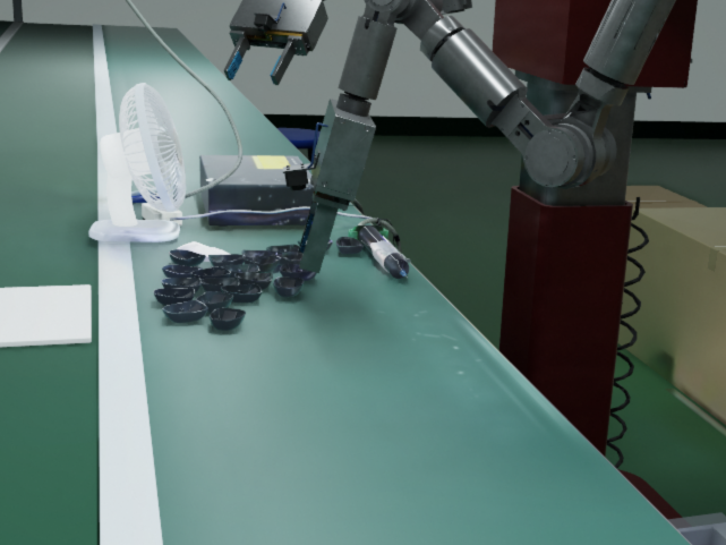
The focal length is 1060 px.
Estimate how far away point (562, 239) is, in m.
1.445
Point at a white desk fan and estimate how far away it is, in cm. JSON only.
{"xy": [122, 168], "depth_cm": 141.5}
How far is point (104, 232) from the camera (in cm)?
142.9
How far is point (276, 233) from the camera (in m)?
1.534
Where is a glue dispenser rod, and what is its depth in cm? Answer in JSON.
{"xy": [394, 264], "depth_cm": 134.3}
